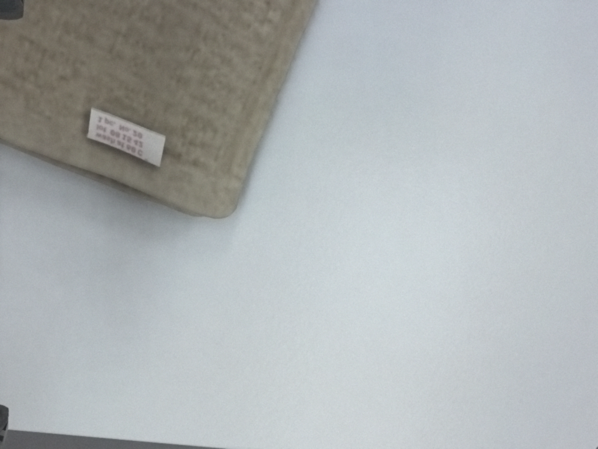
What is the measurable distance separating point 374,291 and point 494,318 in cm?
7.7

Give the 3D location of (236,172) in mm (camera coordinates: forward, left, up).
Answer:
(277, 25, 20)

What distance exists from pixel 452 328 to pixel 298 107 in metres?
0.14

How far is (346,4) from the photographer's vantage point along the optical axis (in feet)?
0.98

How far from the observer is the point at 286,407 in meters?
0.32

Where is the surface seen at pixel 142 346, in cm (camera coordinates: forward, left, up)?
(29.0, 6.5, -5.0)

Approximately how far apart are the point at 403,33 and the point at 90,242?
16.2cm

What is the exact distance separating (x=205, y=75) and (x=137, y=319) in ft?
0.33

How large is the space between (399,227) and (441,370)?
3.20 inches

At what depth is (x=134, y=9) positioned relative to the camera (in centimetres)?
25.5

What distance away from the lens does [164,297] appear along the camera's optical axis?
29.0cm

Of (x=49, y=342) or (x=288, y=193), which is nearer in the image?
(x=49, y=342)

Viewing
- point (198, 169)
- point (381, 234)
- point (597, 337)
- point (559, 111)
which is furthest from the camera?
point (597, 337)

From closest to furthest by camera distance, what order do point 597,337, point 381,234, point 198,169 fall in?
point 198,169, point 381,234, point 597,337

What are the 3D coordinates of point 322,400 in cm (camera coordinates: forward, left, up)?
(33.1, -1.1, -8.3)

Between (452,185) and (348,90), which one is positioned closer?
(348,90)

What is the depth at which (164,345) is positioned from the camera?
294 mm

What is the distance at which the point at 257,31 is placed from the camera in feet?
0.90

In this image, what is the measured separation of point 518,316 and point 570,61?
13.4 cm

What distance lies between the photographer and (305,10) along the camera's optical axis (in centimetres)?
28.3

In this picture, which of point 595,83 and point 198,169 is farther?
point 595,83

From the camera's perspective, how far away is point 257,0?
0.27 meters

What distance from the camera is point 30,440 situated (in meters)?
1.07
